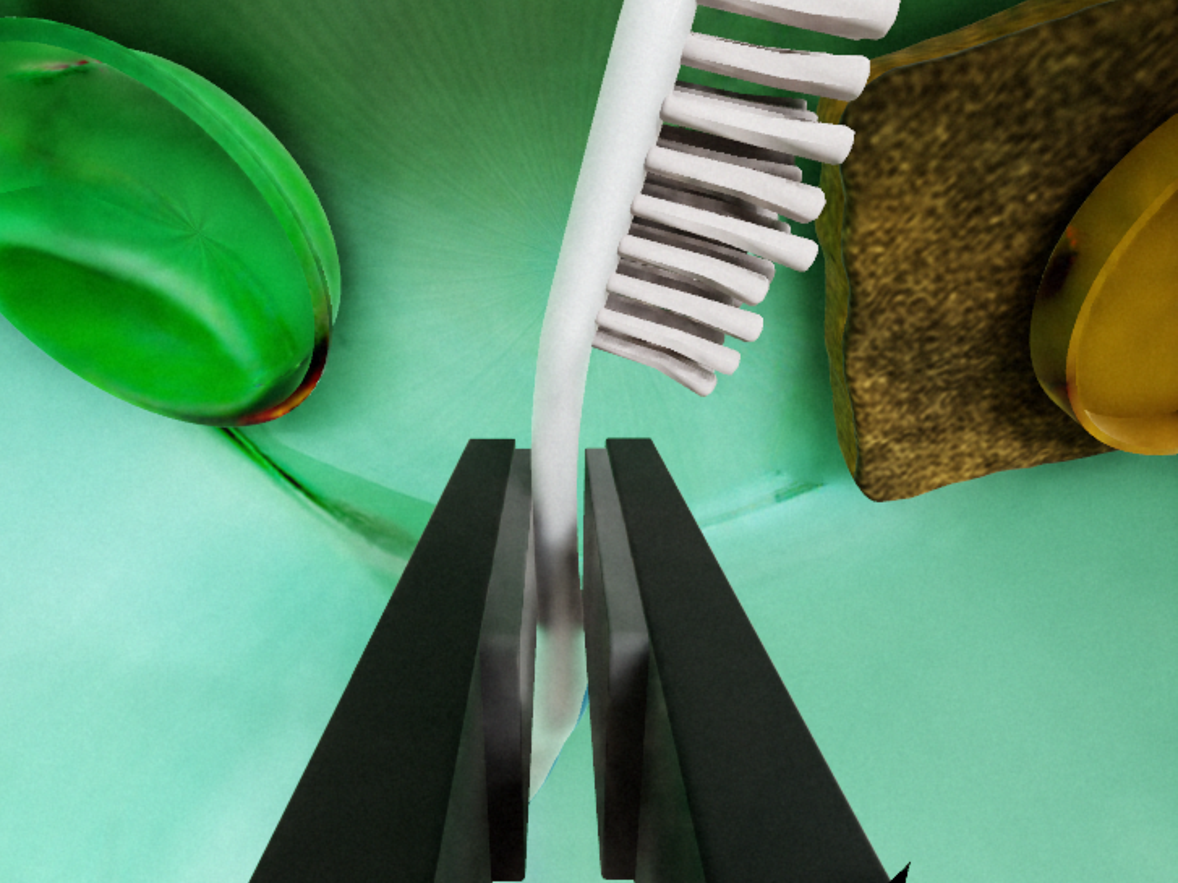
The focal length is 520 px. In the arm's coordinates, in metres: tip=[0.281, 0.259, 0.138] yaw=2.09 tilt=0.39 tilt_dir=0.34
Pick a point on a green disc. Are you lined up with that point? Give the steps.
Green disc: at (112, 256)
Where the gripper would land: (580, 260)
Gap right in the image ≈ -0.136 m
Gap up in the image ≈ 0.000 m
Image right, in the arm's axes = (cos(yaw), sin(yaw)) = (cos(2.09), sin(2.09)) = (-0.496, 0.868)
Image up, in the arm's axes = (-sin(yaw), cos(yaw)) = (-0.868, -0.496)
Move = gap right · image right + gap up · image up = -0.136 · (-0.496, 0.868) + 0.000 · (-0.868, -0.496) = (0.067, -0.118) m
New position = tip + move = (0.281, 0.259) + (0.067, -0.118) = (0.348, 0.141) m
Length of the move = √(0.067² + (-0.118)²) = 0.136 m
Lined up (within 0.02 m)? 0.136 ≥ 0.02, so no
